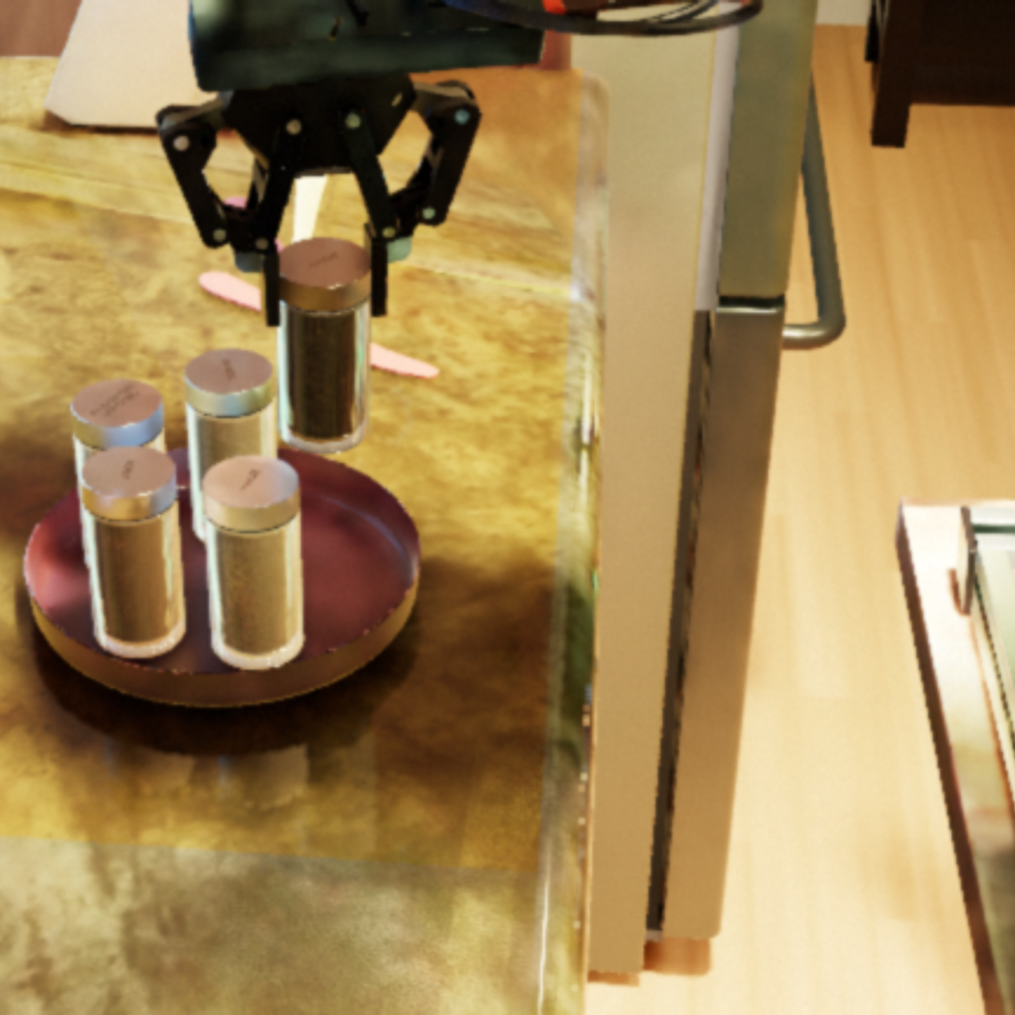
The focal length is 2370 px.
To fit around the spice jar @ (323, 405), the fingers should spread 4 cm.
